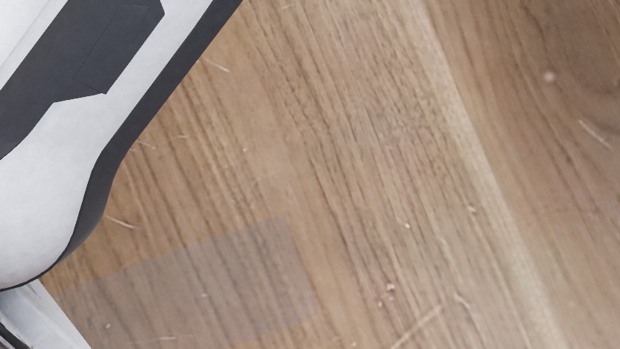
Input: Between the clear film strip at (155, 298) and point (474, 1), what's the distance? Answer in a sentence.
Output: They're about 22 centimeters apart.
Input: Nearer to camera: point (39, 124), or point (564, 341)? Tell me briefly.
Output: Closer: point (39, 124)
Input: Point (238, 129) — depth? Tell me briefly.
Output: 182 centimeters or so.
Input: How far is the clear film strip at (155, 298) from me, looking through this camera? Tell me briefly.
Output: Roughly 178 centimeters from the viewpoint.
Input: point (451, 130) further than 80 centimeters from cam
Reply YES or NO.
Output: YES
